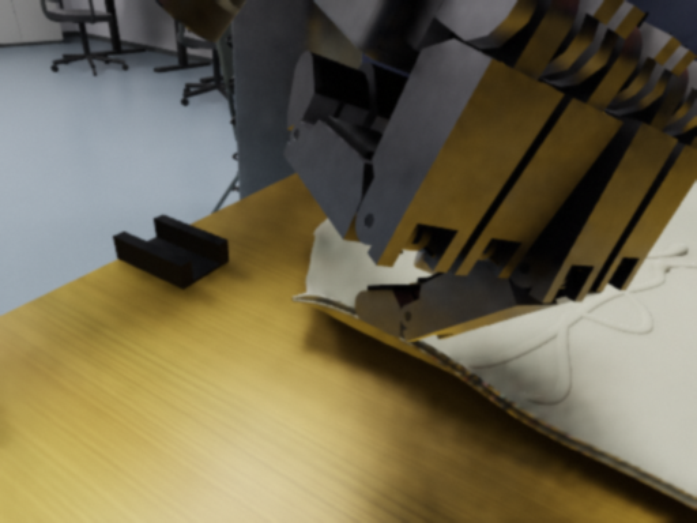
How far from the camera would you say the surface at (x=557, y=343) is? 32.9 centimeters
How far into the scene is the surface at (x=625, y=76), counting from the camera? 11.4 centimeters
How far is the surface at (x=162, y=469) located from the surface at (x=625, y=76)? 24.7 centimeters
Give me the depth of the surface at (x=157, y=469). 23.2 centimeters
What depth would a depth sensor at the camera report for the surface at (x=531, y=324)? 34.7 centimeters
